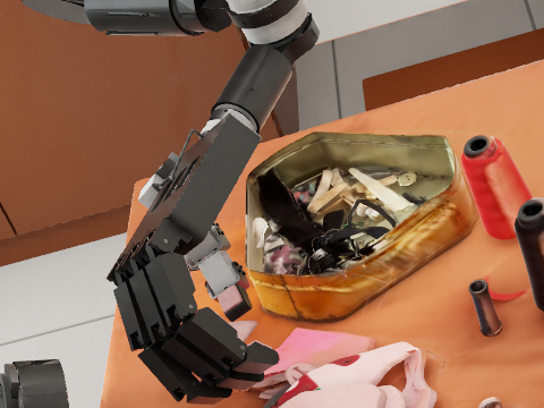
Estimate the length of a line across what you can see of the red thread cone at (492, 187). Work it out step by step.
Physical span ≈ 5.1 cm
Opposite edges: (472, 194), (522, 177)
Span in the image = √((522 - 472)² + (194 - 177)²) = 53 px
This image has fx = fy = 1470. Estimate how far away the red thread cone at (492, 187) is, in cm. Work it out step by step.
Depth = focal length × physical span / span in the image = 1470 × 5.1 / 53 = 141.5 cm
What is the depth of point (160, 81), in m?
2.866
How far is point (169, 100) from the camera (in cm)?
289.3
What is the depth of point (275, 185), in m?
1.602
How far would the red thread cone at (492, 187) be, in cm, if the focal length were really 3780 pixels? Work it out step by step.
Depth = focal length × physical span / span in the image = 3780 × 5.1 / 53 = 363.7 cm
